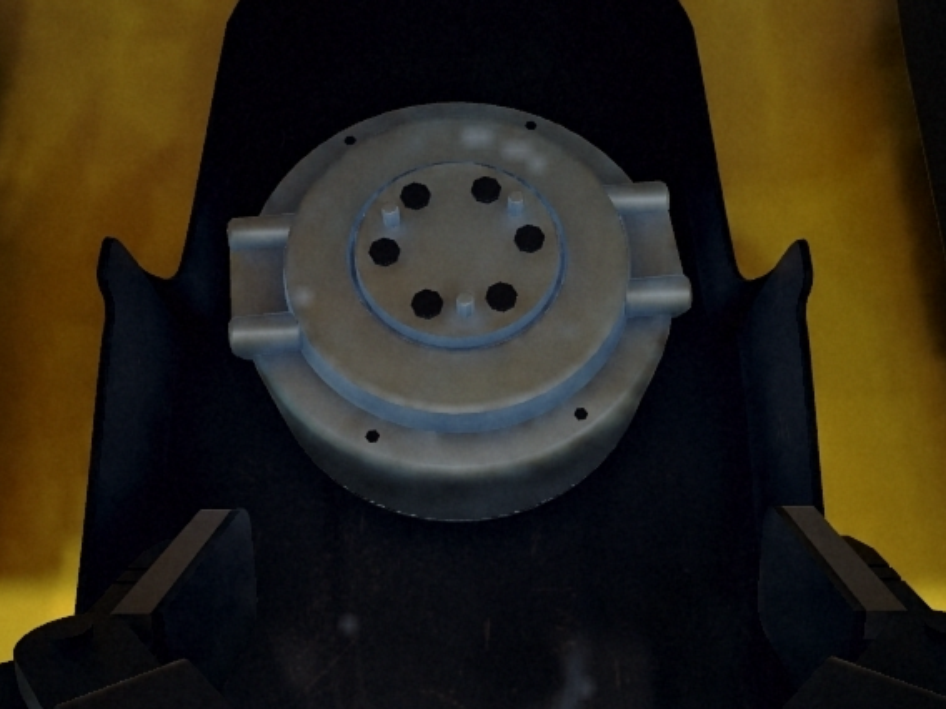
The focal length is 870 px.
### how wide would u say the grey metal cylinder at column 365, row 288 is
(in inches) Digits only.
3.7

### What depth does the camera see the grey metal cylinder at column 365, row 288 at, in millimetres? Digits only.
175

